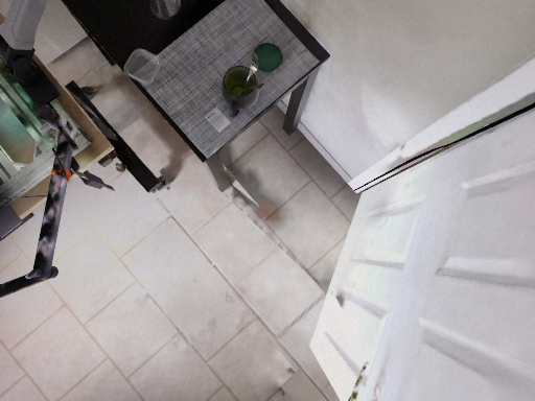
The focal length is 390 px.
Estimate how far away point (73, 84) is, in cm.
177.0
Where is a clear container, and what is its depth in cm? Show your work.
Position in the image: (134, 64)
Opposite edges: (128, 58), (156, 73)
Size in the image = sqrt((156 - 128)^2 + (73 - 58)^2) = 32 px
Real size ≈ 9.0 cm
Distance = focal length * real size / size in the image = 390 * 9.0 / 32 = 109.7 cm
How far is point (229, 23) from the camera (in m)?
1.171
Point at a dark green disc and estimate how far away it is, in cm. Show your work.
Position in the image: (264, 55)
Opposite edges: (264, 42), (273, 70)
Size in the image = sqrt((273 - 264)^2 + (70 - 42)^2) = 29 px
Real size ≈ 9.0 cm
Distance = focal length * real size / size in the image = 390 * 9.0 / 29 = 121.0 cm
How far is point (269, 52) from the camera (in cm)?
116.3
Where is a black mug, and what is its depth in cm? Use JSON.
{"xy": [235, 78], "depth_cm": 112.0}
